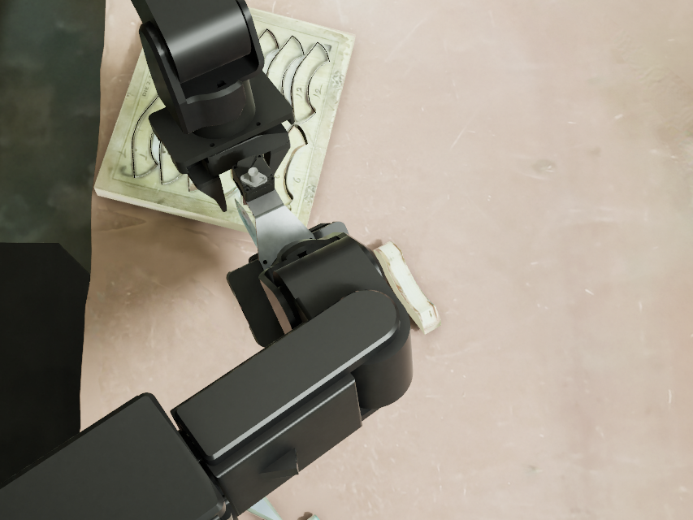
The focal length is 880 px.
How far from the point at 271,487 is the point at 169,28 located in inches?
12.34

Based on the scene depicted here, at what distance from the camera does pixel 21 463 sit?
60.71 inches

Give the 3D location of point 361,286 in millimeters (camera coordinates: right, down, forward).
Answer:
(10, 17, 575)

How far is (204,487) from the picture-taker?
472mm

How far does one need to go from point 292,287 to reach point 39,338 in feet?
3.82

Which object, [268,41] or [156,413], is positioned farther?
[268,41]

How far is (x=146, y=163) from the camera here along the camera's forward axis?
0.87 m

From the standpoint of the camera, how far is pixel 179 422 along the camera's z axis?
0.52 meters

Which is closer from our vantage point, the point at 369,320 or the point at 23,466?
the point at 369,320

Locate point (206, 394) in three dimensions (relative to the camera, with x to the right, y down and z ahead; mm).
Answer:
(-83, 80, 523)

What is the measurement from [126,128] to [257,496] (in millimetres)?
463

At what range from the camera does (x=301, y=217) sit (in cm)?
86.8

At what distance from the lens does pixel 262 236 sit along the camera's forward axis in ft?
2.22

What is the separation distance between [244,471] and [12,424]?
3.888ft

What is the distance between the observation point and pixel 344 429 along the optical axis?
0.56 meters

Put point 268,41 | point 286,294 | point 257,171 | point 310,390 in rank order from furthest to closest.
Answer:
point 268,41, point 257,171, point 286,294, point 310,390

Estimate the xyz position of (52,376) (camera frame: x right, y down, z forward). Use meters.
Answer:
(-0.532, 0.211, 1.592)

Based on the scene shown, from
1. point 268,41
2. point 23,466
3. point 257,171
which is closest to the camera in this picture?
point 257,171

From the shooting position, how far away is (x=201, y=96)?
0.64 meters

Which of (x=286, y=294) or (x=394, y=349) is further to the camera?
(x=286, y=294)

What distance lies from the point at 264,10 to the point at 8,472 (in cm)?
100.9

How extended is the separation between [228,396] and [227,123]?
0.786ft

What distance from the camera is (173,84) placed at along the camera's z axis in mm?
625
